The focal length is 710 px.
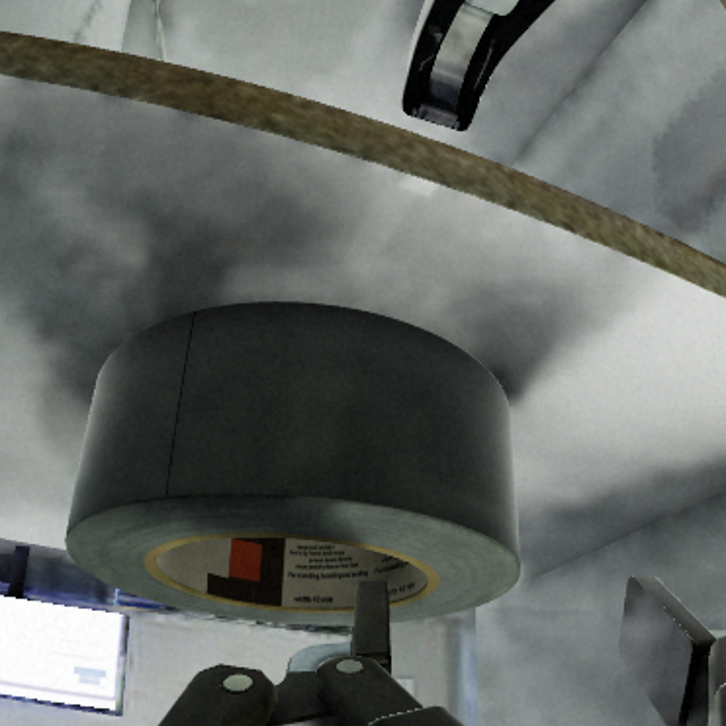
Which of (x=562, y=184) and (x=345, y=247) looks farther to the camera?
(x=562, y=184)

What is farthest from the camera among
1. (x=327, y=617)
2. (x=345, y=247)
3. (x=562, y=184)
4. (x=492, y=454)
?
(x=562, y=184)

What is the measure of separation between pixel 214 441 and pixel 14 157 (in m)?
0.072

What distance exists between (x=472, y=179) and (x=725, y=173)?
0.216 metres

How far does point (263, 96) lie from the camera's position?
0.415 ft

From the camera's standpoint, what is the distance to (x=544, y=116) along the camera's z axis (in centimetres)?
46.5

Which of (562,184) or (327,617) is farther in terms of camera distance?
(562,184)

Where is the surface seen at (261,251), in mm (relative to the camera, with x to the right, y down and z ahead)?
(-22, -24, 150)

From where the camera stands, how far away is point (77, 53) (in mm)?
116

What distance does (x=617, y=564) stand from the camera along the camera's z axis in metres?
0.302

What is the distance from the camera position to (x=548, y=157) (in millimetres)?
456

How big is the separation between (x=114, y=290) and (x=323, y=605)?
125 millimetres

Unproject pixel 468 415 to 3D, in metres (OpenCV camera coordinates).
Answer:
(0.025, 0.013, 0.169)

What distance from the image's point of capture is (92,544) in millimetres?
172

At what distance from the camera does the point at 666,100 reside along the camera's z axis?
13.49 inches

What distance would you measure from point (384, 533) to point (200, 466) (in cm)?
4.3

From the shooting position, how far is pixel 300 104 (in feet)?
0.423

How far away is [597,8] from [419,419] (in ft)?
1.155

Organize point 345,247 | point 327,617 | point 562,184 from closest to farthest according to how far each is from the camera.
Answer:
point 345,247 < point 327,617 < point 562,184

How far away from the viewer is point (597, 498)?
26.1 centimetres

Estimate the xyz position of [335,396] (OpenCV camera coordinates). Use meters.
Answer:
(-0.006, 0.007, 0.152)

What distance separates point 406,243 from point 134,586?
0.138m
